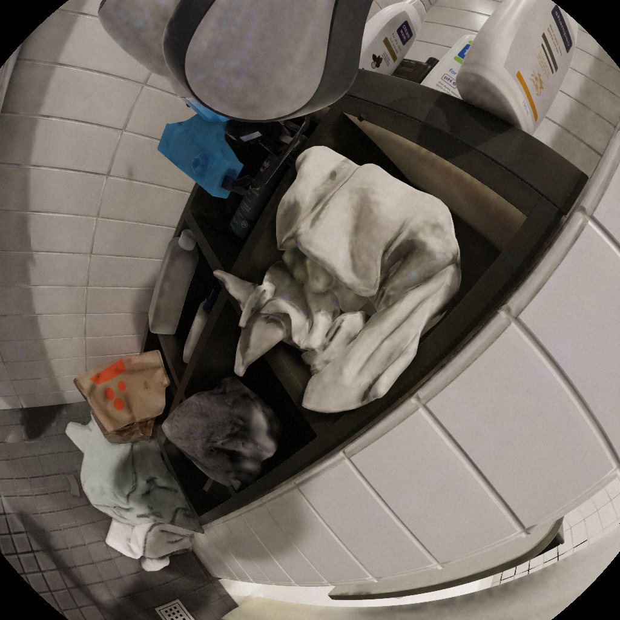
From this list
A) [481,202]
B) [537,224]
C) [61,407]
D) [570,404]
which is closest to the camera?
[570,404]

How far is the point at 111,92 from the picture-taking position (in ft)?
0.688

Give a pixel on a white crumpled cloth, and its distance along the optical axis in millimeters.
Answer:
(407, 246), 183 millimeters

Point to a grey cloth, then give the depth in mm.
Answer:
(220, 412), 350 mm

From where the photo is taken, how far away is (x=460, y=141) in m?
0.151

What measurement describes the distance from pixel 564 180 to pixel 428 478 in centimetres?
21.5

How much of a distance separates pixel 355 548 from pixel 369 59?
55.6cm

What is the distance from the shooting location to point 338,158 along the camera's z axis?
0.215 m

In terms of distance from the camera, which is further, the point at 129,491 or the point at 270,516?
the point at 129,491

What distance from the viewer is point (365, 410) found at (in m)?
0.206

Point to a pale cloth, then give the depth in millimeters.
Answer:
[140, 487], 438 millimeters

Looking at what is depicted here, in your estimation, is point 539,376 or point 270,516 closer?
point 539,376

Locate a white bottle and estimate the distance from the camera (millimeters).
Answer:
(501, 76), 96 millimeters

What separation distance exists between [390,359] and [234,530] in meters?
0.358

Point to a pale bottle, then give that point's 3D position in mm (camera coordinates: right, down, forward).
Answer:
[166,315], at (-269, 10, 458)

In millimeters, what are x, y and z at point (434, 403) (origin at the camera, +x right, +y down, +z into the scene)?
(74, 55, 142)

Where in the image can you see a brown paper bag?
(125, 393)

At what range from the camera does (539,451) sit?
0.099 metres

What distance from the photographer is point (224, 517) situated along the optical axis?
31.1 cm

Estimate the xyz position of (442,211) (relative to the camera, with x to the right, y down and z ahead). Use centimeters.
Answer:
(9.7, -7.2, 17.3)

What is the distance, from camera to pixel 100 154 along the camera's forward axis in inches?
10.46

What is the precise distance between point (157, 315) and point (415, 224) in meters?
0.456

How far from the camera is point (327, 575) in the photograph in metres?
0.192
